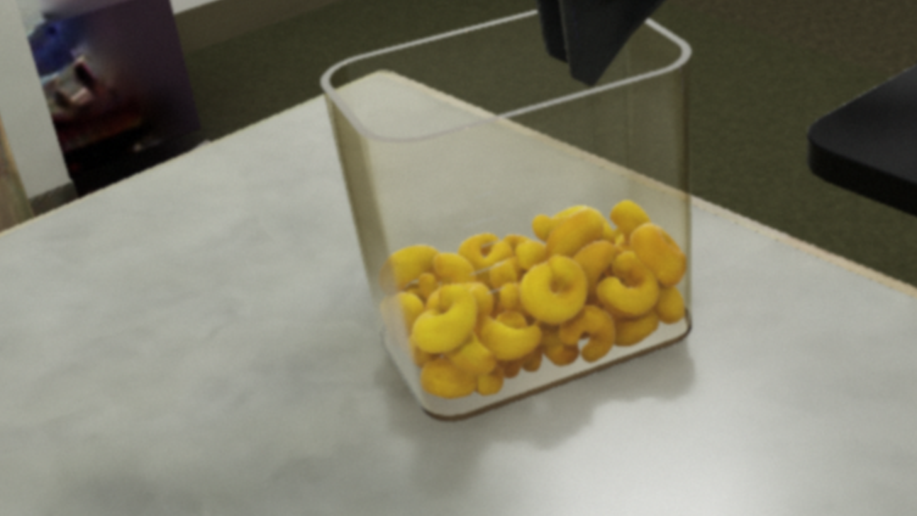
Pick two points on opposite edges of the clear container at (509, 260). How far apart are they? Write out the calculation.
Actual size ~ 17.8 cm
Edge pixels: (495, 20), (578, 378)
Size in pixels = sqrt((578 - 495)**2 + (378 - 20)**2) = 367 px
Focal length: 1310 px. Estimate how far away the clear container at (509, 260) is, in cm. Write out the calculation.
Depth = focal length * actual size / size in pixels = 1310 * 17.8 / 367 = 63.5 cm
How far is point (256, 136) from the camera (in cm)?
90.6
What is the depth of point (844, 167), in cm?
87.8
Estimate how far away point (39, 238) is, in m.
0.808
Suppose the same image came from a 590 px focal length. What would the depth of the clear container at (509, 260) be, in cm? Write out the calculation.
Depth = focal length * actual size / size in pixels = 590 * 17.8 / 367 = 28.6 cm
